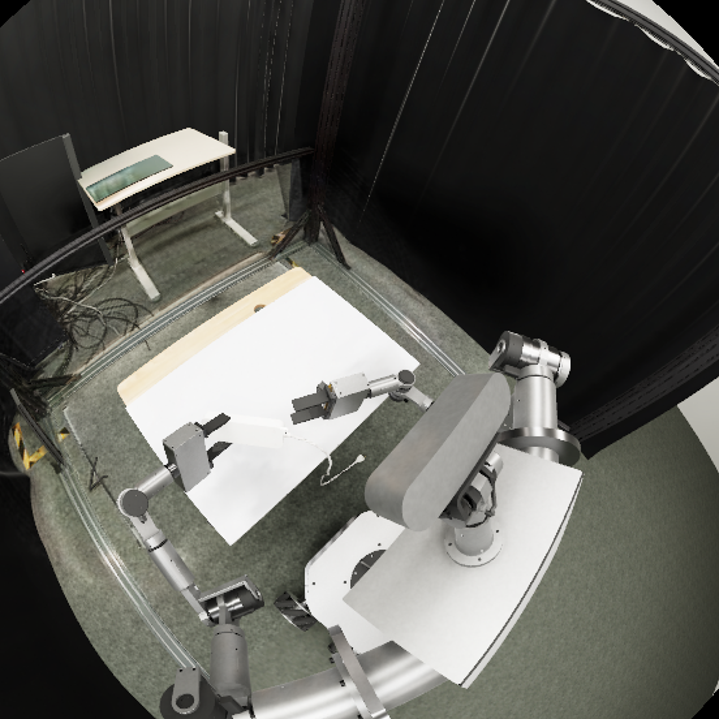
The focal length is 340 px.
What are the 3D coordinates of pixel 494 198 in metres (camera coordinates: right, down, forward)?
(0.739, -0.879, 1.599)

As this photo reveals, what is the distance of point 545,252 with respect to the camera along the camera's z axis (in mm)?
1547

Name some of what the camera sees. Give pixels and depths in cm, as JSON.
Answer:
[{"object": "white power strip", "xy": [274, 434], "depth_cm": 75.5}]

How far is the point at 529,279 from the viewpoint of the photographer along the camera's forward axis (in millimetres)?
1688

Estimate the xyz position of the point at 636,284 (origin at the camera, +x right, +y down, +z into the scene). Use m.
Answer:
(1.388, -0.393, 1.266)

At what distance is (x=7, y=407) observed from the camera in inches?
43.62

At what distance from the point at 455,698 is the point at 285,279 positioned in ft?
6.84

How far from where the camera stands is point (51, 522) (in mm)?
990

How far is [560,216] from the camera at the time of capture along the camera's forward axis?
1400 mm

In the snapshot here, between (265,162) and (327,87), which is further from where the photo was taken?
(265,162)

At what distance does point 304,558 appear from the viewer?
1264 mm

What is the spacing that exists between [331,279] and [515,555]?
199.7 centimetres

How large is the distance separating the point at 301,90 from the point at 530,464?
82.06 inches

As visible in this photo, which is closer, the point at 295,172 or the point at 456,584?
the point at 456,584

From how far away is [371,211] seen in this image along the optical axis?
2.12 m

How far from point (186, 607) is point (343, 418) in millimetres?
1108

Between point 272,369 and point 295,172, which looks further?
point 295,172

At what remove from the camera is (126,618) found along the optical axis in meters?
0.90
